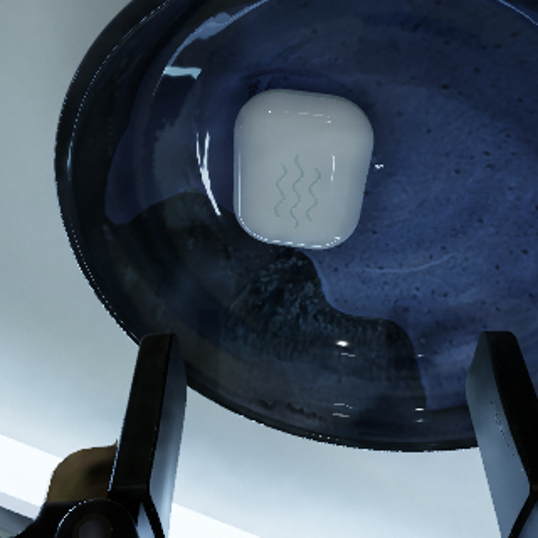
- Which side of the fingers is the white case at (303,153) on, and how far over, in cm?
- left 0.4cm
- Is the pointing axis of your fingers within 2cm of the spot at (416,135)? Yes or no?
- no
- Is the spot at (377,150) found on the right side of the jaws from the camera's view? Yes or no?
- yes
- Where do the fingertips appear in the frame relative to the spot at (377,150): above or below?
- below
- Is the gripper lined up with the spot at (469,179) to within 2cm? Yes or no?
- no
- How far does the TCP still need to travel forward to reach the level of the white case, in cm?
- 7.4cm
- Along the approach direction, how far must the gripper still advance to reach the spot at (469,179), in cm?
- 8.4cm
